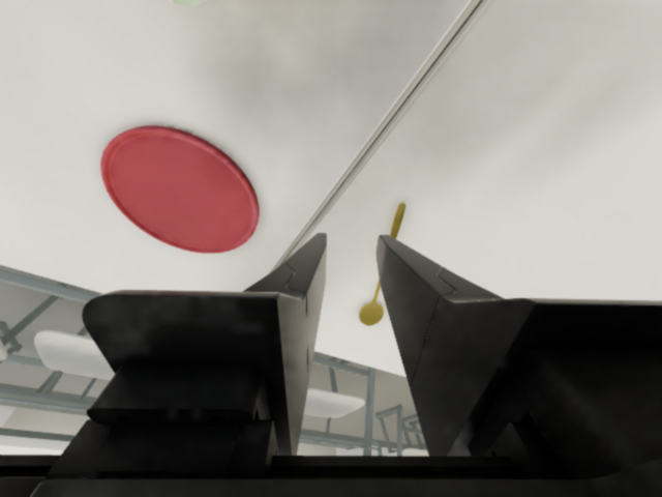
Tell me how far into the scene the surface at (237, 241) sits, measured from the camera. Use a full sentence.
The distance from the camera to the surface at (237, 241) comes out to 18.4 cm.
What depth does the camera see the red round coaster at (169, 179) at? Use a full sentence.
The red round coaster at (169, 179) has a depth from the camera of 15.0 cm.
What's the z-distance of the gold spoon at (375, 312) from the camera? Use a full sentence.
The depth of the gold spoon at (375, 312) is 24.7 cm.
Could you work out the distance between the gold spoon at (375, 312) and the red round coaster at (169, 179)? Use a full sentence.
The segment joining the gold spoon at (375, 312) and the red round coaster at (169, 179) has a length of 19.8 cm.
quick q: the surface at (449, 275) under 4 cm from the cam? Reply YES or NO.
NO
